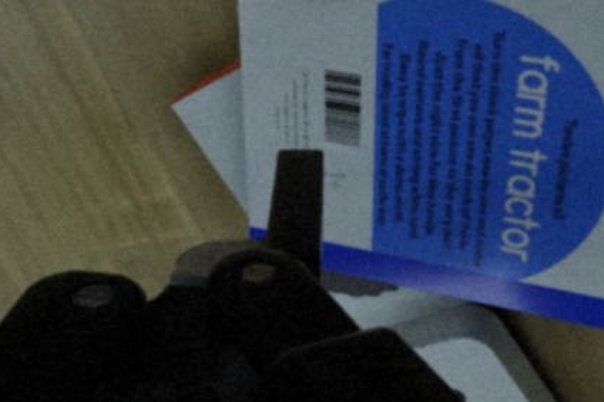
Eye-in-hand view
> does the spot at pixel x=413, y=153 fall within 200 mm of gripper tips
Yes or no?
yes
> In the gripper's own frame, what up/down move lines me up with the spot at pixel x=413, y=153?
26 mm down
